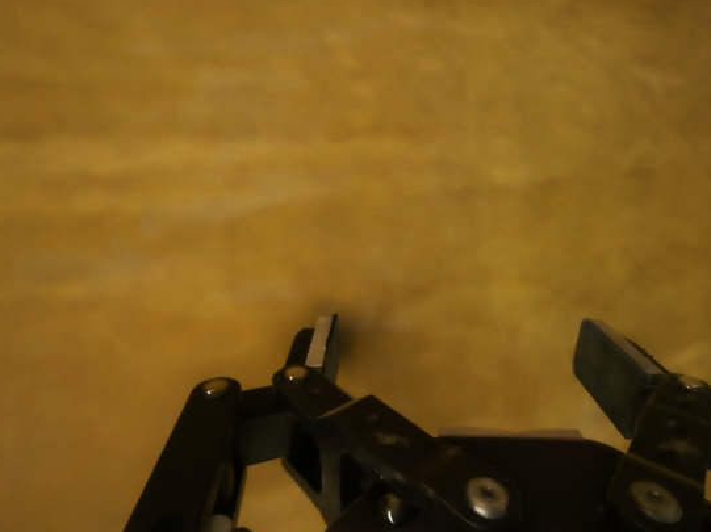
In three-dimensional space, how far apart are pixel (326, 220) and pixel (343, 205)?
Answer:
Somewhere around 0.009m.
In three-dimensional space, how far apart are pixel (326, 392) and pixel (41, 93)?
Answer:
Somewhere around 0.115m.
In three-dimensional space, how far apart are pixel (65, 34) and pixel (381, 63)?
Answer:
Somewhere around 0.100m.
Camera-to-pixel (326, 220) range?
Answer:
The depth is 0.158m.
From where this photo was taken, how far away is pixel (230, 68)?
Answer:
About 0.144m from the camera.
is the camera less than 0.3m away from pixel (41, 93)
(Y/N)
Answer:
Y
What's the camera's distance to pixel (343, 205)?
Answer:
I'd estimate 0.160m.
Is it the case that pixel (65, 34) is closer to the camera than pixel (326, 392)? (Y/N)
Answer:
N
